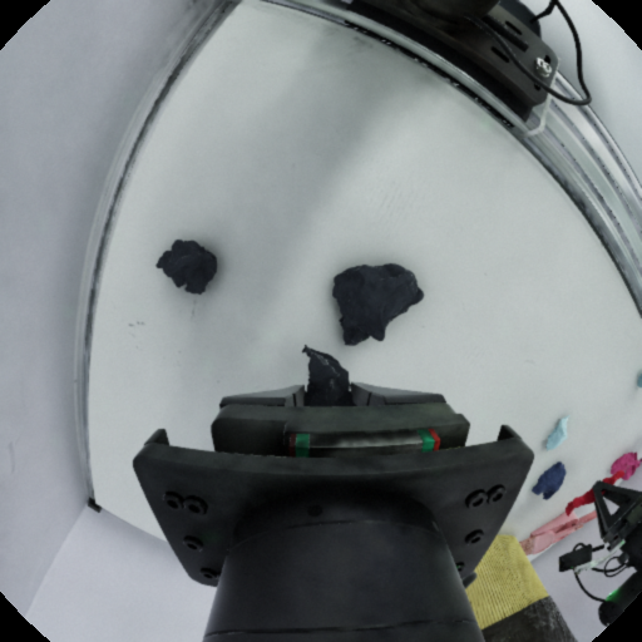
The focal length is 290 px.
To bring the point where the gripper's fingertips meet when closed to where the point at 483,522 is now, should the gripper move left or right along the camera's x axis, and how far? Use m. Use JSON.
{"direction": "right", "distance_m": 0.042}

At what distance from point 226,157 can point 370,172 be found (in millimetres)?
99

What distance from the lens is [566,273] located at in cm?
19.7

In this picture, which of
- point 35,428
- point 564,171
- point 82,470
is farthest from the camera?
point 82,470

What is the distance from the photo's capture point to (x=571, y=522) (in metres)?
0.372

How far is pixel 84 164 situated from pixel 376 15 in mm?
248

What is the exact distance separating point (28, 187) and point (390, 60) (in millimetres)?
268

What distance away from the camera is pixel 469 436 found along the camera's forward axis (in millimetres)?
258

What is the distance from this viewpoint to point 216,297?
0.205m

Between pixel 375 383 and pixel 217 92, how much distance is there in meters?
0.257

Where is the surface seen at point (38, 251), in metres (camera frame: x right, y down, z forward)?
(-0.222, -0.055, 0.145)

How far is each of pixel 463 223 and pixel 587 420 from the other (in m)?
0.352

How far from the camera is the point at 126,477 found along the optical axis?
0.945 ft

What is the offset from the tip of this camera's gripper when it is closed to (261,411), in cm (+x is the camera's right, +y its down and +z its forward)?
(-2.1, -1.7, -8.3)

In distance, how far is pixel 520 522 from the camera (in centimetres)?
35.3

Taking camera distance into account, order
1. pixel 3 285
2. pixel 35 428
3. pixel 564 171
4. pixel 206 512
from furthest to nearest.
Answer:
pixel 35 428 → pixel 564 171 → pixel 3 285 → pixel 206 512

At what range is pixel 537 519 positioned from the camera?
360 millimetres

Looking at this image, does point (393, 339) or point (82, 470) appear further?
point (82, 470)

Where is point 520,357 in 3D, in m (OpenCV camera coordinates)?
(0.188, 0.035, 0.226)

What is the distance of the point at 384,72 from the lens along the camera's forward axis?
0.482 feet

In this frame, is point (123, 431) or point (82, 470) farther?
point (82, 470)

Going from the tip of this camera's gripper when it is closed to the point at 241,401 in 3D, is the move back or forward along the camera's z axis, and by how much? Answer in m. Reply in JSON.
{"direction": "back", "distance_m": 0.076}

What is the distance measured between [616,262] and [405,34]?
31.4 cm

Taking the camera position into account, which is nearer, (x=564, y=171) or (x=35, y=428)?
(x=564, y=171)

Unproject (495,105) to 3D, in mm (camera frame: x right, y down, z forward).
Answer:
(131, -161, 146)

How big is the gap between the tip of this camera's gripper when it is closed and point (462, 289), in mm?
132

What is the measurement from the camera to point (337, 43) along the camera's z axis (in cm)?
13.8
